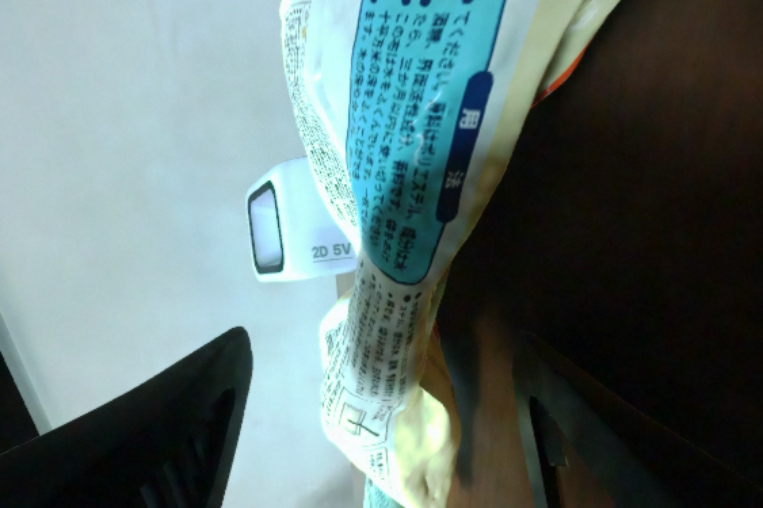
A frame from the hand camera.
From the fingertips, the distance to the spot at pixel (308, 137) comes to 3.2 inches.
To bring the tool in line with the spot at pixel (451, 281), nudge it right.
The camera depth at the spot at pixel (451, 281) is 5.8 inches.
